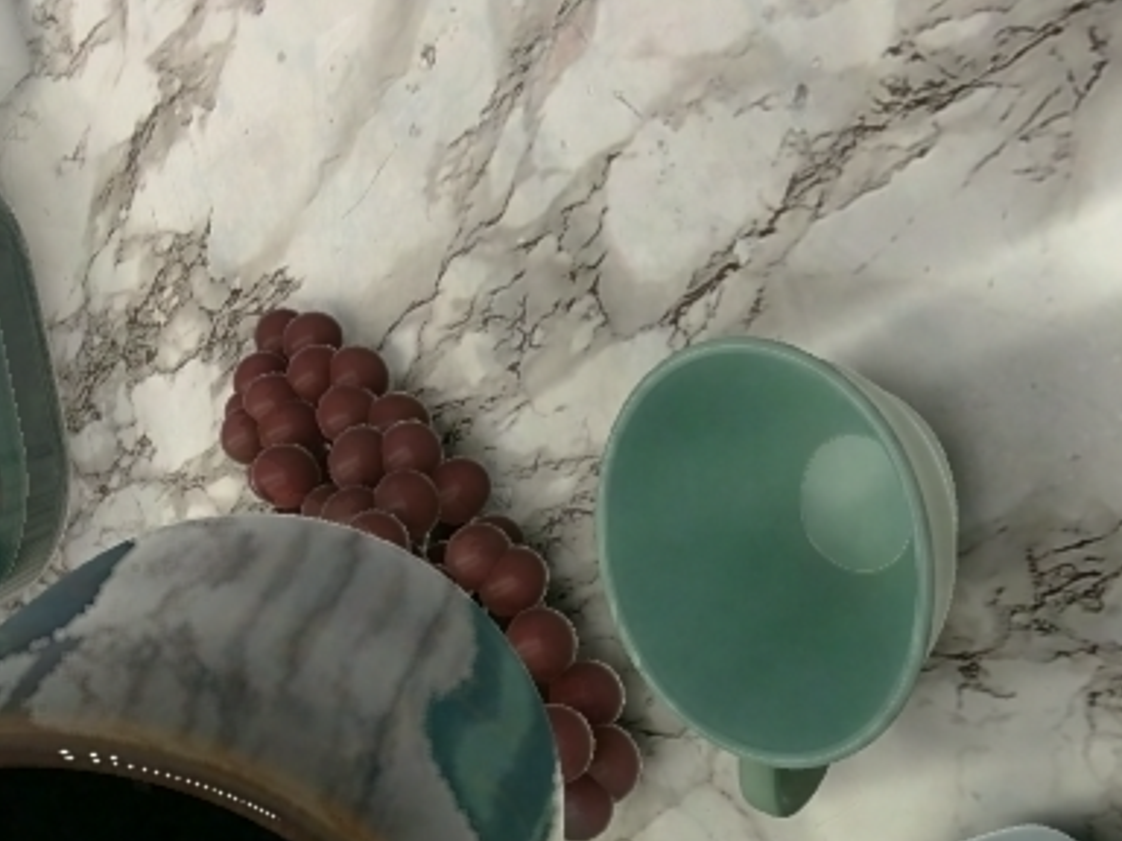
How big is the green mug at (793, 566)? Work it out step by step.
Real size ≈ 9.1 cm
Opposite edges: (631, 391), (911, 693)
Size in pixels = √((911 − 631)² + (693 − 391)²) = 412 px
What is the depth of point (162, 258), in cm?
50.9
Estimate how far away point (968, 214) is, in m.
0.303
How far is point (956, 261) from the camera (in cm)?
30.6
